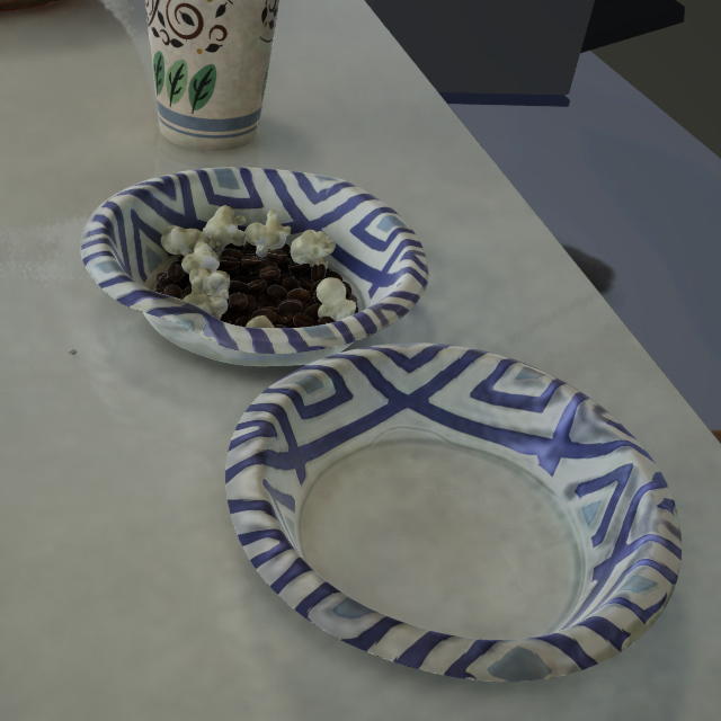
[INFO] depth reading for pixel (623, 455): 12.8 in.
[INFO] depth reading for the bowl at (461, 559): 12.7 in.
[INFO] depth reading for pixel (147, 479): 13.2 in.
